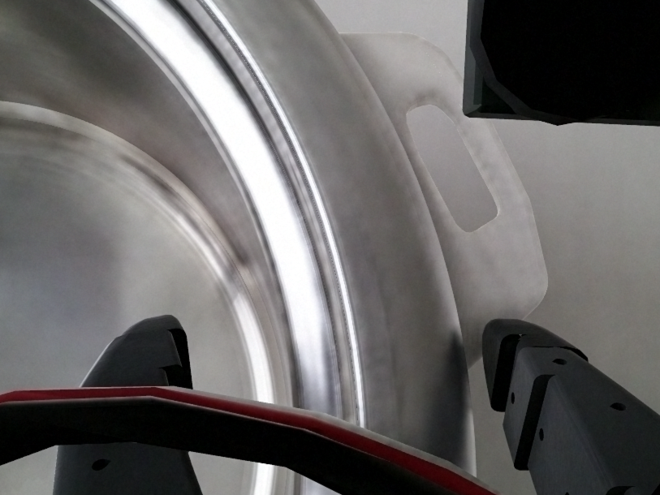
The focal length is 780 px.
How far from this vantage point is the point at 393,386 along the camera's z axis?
9.4 centimetres

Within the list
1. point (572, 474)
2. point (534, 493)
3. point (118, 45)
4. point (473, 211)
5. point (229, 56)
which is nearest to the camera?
point (572, 474)

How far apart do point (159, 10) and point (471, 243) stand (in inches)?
2.53

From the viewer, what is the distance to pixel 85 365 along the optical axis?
0.629 feet

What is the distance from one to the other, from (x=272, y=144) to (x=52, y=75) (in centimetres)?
9.0

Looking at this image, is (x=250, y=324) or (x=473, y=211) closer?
(x=250, y=324)

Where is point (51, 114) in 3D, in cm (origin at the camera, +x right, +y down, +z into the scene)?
(-7.2, -3.4, 19.9)

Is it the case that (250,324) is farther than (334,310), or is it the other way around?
(250,324)

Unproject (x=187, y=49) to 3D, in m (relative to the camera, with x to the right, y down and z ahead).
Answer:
(-0.021, -0.029, 0.115)

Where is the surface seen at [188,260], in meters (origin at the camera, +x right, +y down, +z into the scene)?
(-0.036, 0.003, 0.198)

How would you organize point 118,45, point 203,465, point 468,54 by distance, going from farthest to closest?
1. point 203,465
2. point 118,45
3. point 468,54

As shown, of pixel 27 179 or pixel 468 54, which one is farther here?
pixel 27 179

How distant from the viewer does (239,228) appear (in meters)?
0.160

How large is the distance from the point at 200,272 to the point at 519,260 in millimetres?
91

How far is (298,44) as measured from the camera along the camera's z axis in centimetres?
10.4

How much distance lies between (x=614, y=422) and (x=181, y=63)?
7.7 cm

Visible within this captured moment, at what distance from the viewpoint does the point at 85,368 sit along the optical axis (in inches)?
7.54

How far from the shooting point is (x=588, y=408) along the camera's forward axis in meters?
0.086

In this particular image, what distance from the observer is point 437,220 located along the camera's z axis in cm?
13.6

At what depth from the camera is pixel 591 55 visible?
0.060ft

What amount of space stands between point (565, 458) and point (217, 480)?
0.385 feet

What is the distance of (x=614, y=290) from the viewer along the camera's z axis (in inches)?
10.93

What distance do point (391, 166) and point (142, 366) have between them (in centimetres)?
4.1
